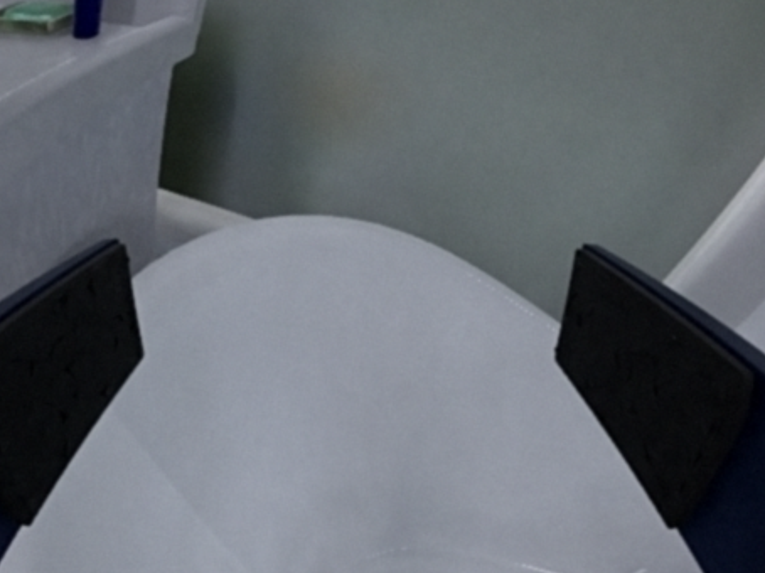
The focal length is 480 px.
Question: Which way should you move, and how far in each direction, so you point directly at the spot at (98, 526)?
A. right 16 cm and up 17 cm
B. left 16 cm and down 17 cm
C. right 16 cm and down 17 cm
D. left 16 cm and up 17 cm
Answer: B. left 16 cm and down 17 cm

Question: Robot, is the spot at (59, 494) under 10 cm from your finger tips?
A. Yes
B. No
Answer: B. No

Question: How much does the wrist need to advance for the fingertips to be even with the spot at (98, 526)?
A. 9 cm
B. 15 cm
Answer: A. 9 cm

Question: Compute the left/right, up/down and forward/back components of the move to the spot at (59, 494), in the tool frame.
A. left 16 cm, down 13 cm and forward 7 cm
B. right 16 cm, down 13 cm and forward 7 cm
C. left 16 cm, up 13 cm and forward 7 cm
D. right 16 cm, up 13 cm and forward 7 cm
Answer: A. left 16 cm, down 13 cm and forward 7 cm

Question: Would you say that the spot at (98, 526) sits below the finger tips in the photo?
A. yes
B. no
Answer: A. yes

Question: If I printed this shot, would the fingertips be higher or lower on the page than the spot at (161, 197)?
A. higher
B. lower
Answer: B. lower

